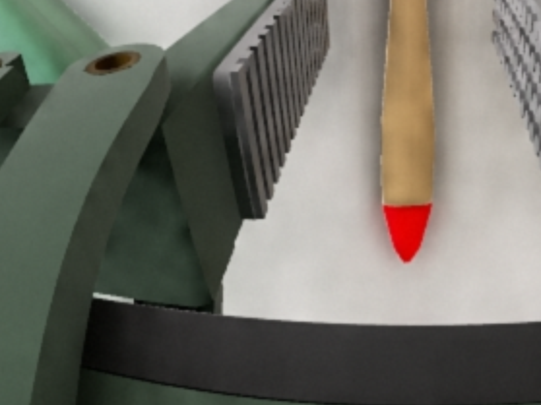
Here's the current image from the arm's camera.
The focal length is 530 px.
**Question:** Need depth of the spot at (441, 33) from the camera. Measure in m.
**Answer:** about 0.132 m

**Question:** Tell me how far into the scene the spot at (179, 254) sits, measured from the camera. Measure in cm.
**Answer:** about 5.7 cm

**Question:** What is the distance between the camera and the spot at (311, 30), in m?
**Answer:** about 0.099 m

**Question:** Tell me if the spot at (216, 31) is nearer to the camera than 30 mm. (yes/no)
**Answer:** no

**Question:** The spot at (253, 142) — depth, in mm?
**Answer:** about 66 mm

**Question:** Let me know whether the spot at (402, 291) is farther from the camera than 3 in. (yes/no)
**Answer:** yes

